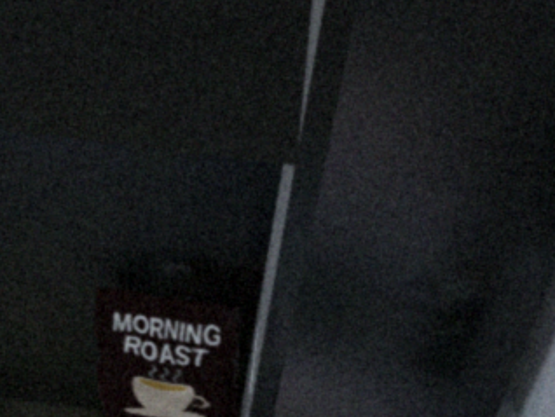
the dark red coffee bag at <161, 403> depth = 1.33m
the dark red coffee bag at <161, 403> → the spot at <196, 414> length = 0.03m
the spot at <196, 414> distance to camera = 1.34m
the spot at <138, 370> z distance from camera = 1.32m
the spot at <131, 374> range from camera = 1.32m
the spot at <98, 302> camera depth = 1.28m
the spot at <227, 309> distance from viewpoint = 1.28m
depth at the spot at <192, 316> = 1.28m
